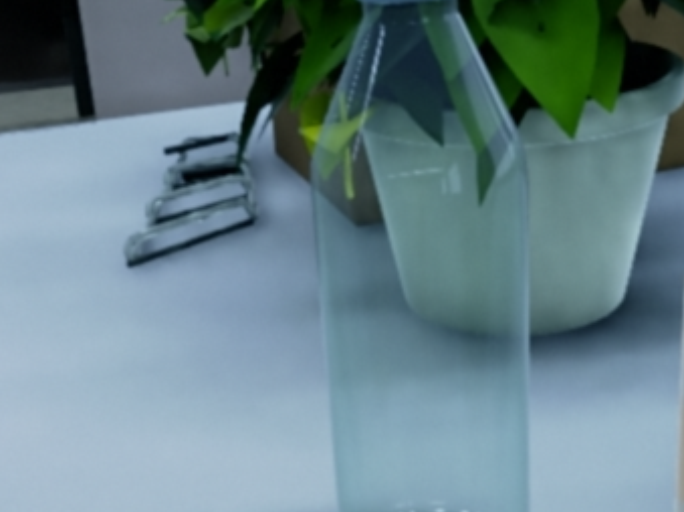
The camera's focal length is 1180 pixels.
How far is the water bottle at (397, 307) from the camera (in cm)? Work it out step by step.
Physical size ≈ 6.5 cm
Opposite edges: (321, 313), (528, 297)
Size in the image = √((528 - 321)² + (313 - 297)²) = 208 px
Distance from the camera = focal length · physical size / size in the image = 1180 · 6.5 / 208 = 36.9 cm
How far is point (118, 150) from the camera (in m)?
1.010
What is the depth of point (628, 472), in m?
0.473
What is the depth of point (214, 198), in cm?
85.8
